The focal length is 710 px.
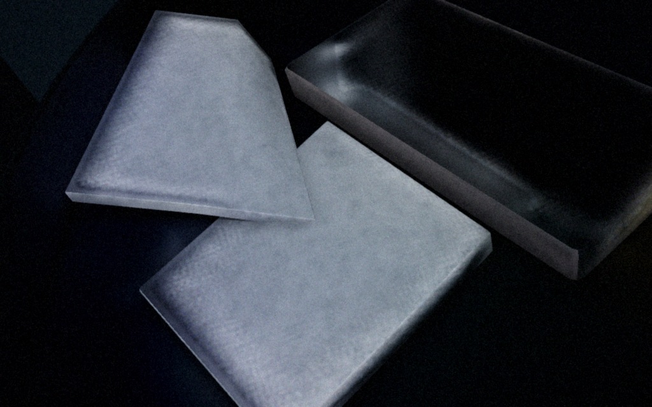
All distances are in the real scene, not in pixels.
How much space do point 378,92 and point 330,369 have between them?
0.404 ft

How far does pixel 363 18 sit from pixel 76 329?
0.189 meters

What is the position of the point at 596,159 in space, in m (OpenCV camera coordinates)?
(0.097, -0.016, 0.252)

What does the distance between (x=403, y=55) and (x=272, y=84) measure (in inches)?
2.43

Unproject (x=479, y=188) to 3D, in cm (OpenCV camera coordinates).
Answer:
(5.6, -0.5, 25.7)

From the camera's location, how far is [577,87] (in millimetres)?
275

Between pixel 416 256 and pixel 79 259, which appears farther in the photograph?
pixel 79 259

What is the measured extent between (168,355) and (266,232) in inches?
2.36

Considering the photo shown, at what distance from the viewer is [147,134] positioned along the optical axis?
0.301 meters

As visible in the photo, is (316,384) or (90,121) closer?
(316,384)

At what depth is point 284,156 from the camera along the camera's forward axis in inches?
11.62

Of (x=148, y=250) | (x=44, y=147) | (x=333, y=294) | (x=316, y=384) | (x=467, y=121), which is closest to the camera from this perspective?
(x=316, y=384)

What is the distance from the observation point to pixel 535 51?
293mm

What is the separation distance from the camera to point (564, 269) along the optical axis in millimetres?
244

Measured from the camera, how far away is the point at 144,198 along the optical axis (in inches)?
11.15

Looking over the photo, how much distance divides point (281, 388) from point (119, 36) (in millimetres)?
220

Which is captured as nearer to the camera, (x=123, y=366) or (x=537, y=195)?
(x=537, y=195)

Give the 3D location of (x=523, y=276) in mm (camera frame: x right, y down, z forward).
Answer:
(71, 26, 253)

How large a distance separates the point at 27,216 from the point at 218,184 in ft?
0.296

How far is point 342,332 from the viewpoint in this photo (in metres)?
0.244

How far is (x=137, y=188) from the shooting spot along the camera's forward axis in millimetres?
286

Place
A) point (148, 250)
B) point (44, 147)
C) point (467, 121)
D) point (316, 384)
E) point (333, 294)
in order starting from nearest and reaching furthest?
point (316, 384) → point (333, 294) → point (467, 121) → point (148, 250) → point (44, 147)

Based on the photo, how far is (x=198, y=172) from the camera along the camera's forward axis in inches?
11.38
